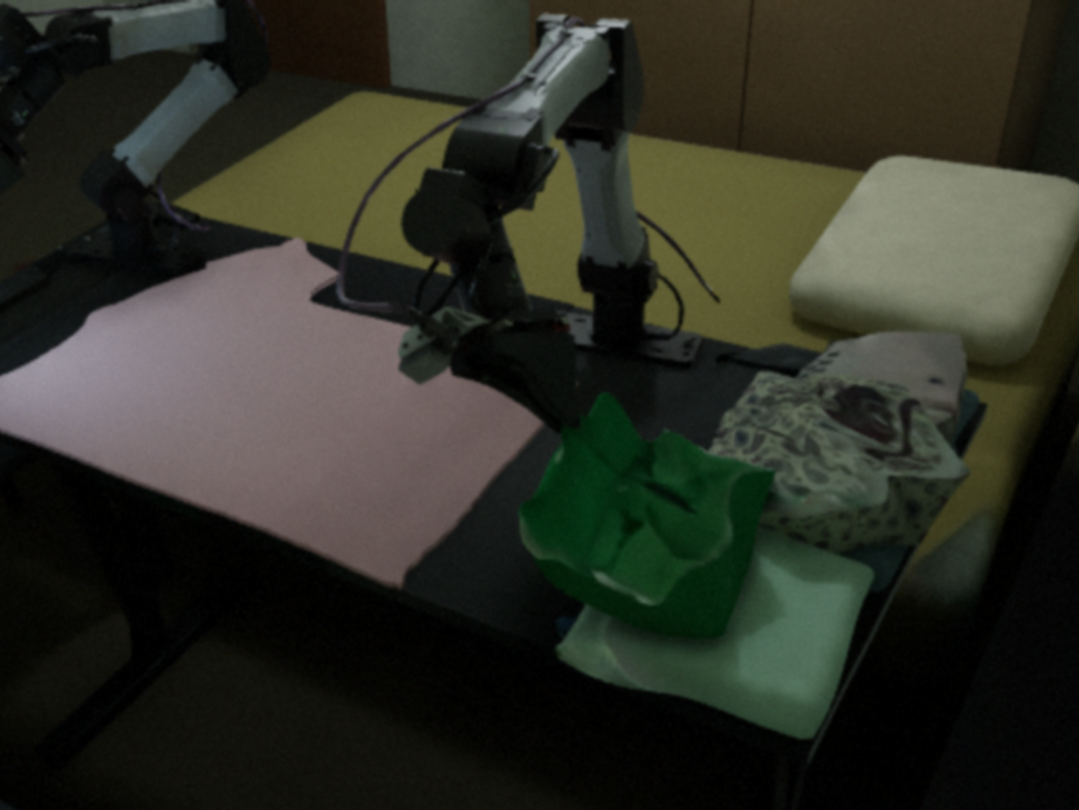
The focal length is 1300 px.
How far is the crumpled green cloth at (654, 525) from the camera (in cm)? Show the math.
Physical size ≈ 19.8 cm
Edges: (544, 474), (749, 569)
Size in pixels = √((749 - 544)² + (569 - 474)²) = 226 px
Depth = focal length × physical size / size in pixels = 1300 × 19.8 / 226 = 113.9 cm
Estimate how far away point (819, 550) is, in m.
1.160
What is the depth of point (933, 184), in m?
2.389
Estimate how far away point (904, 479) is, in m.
1.144
